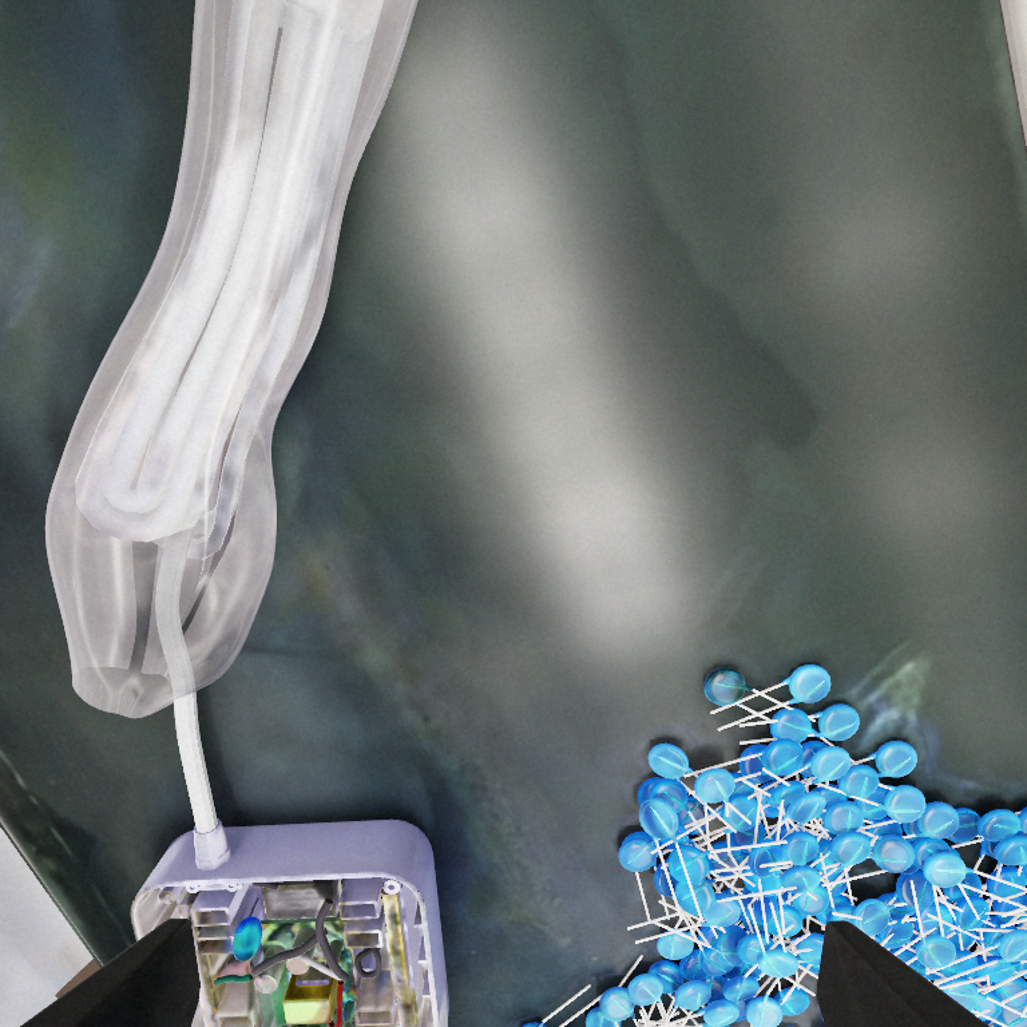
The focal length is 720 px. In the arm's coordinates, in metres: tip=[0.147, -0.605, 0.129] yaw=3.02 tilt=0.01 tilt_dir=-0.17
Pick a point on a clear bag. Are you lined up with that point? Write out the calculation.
Clear bag: at (131, 523)
Going straight down, the gripper lands at: (513, 593)
Gap right in the image ≈ -0.104 m
Gap up in the image ≈ 0.034 m
Image right, in the arm's axes = (cos(yaw), sin(yaw)) = (cos(3.02), sin(3.02)) = (-0.993, 0.121)
Image up, in the arm's axes = (-sin(yaw), cos(yaw)) = (-0.121, -0.993)
Move = gap right * image right + gap up * image up = -0.104 * (-0.993, 0.121) + 0.034 * (-0.121, -0.993) = (0.099, -0.046) m
Target = tip + move = (0.147, -0.605) + (0.099, -0.046) = (0.246, -0.651) m
Distance to move = sqrt(0.099^2 + (-0.046)^2) = 0.109 m
Lined up (within 0.02 m)? 0.109 >= 0.02, so no
